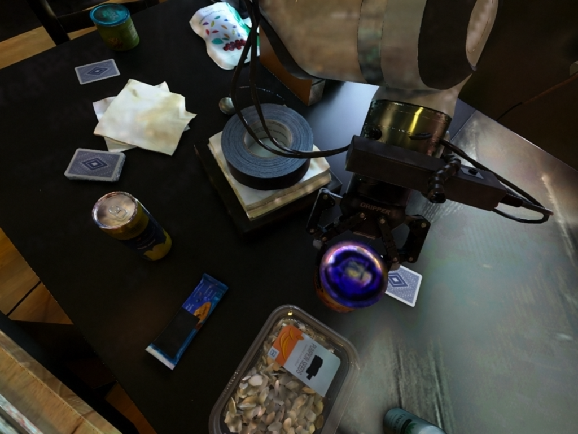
The distance from the camera to the spot at (333, 214) is 52.7 centimeters.
The distance from the camera to the loose napkins at (145, 111) is 57.4 centimeters.
The distance from the camera to the green can at (123, 39) is 64.9 centimeters.
The distance from the camera to the clear plastic container at (336, 424) is 32.8 centimeters.
The distance from the camera to the spot at (238, 221) is 45.9 centimeters.
The distance from the camera to the teal-lidded container at (112, 15) is 62.5 centimeters.
The loose napkins at (145, 111) and the spot at (52, 90) are 23.0 centimeters apart.
